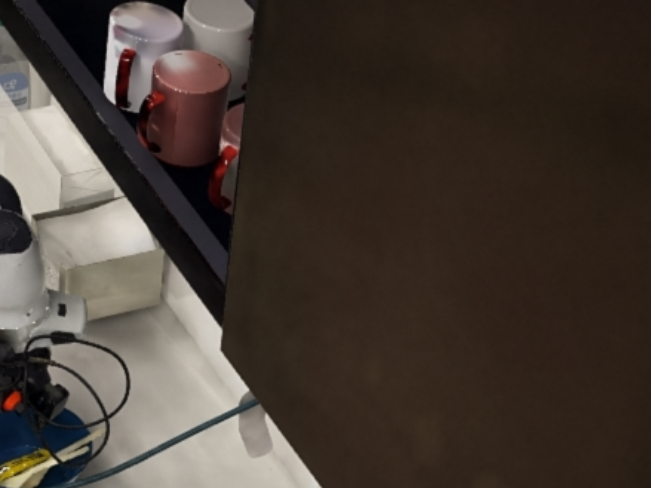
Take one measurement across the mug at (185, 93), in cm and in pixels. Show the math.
True size ≈ 12.1 cm
Opposite edges: (173, 164), (193, 50)
Size in pixels = sqrt((193 - 173)^2 + (164 - 50)^2) = 116 px
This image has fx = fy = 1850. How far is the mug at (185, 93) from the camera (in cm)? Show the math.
Depth = focal length * true size / size in pixels = 1850 * 12.1 / 116 = 193.0 cm
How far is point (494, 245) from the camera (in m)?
1.334
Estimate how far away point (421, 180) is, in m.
1.400
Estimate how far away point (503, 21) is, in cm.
125.6
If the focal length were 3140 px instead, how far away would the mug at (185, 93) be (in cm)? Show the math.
Depth = focal length * true size / size in pixels = 3140 * 12.1 / 116 = 327.5 cm
